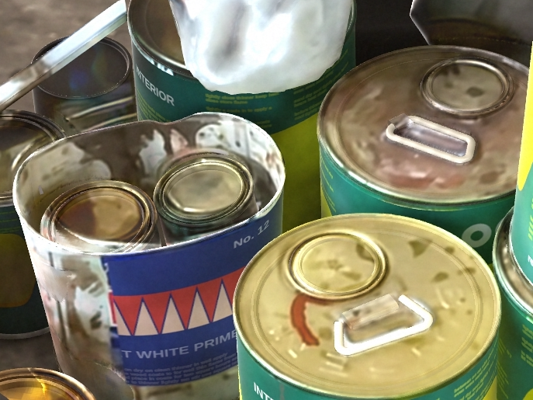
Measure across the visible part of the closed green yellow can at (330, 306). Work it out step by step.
True size: about 17.0 cm
Endpoints: (232, 306), (501, 306)
Size in pixels = 501 - 232 = 269 px
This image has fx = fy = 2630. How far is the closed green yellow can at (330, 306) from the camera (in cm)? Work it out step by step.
Depth = focal length * true size / size in pixels = 2630 * 17.0 / 269 = 166.2 cm
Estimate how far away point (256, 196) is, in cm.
187.4
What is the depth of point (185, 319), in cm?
180.5
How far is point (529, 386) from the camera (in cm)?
168.7
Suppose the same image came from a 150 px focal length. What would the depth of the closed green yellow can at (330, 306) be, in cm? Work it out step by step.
Depth = focal length * true size / size in pixels = 150 * 17.0 / 269 = 9.5 cm
